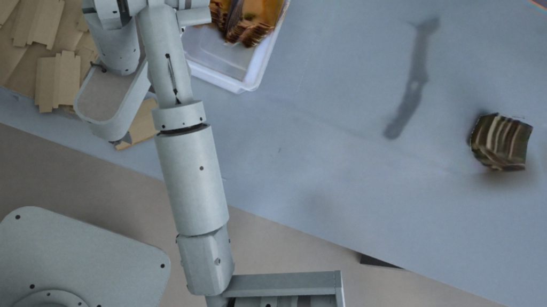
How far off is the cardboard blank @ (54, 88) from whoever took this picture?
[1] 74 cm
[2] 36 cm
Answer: 1
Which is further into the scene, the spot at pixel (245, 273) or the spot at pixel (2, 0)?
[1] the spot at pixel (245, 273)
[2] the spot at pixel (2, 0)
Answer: 1
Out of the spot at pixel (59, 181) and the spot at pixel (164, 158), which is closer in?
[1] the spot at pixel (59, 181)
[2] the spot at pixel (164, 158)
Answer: 2
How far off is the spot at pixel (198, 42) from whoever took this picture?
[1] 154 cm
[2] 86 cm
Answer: 2
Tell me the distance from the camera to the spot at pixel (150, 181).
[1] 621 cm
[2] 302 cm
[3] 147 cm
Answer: 3
